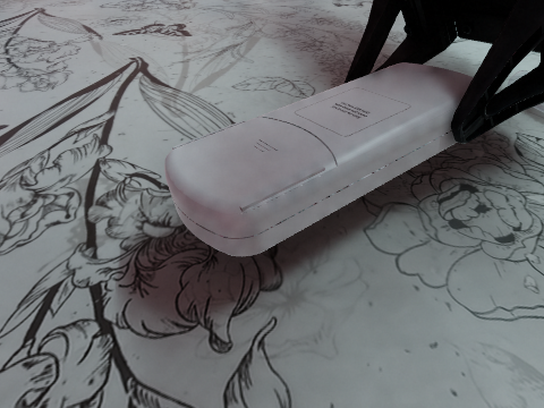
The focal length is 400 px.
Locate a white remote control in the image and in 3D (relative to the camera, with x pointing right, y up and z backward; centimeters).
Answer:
(363, 111), at (3.7, 3.7, -15.9)

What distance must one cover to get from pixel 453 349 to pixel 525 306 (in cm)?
3.2

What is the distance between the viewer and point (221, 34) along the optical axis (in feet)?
1.40

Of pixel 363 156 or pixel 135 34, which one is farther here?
pixel 135 34

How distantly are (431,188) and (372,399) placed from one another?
10.7 cm

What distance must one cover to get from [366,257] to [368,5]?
0.46 m

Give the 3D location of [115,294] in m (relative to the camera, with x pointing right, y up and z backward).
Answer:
(-0.055, -0.032, -0.147)

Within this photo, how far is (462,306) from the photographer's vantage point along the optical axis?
12.9cm

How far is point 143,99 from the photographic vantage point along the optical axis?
0.29 meters

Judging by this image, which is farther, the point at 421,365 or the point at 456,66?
the point at 456,66

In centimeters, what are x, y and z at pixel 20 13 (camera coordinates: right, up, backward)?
(-34.1, 26.1, -57.5)

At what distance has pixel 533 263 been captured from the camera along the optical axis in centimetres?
14.1

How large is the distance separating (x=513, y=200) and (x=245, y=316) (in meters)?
0.13

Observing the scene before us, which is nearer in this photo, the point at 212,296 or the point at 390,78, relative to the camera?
the point at 212,296

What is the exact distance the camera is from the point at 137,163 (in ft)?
0.72

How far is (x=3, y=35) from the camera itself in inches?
18.63

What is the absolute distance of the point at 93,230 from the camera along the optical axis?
0.582 feet

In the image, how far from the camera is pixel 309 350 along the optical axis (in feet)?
0.40
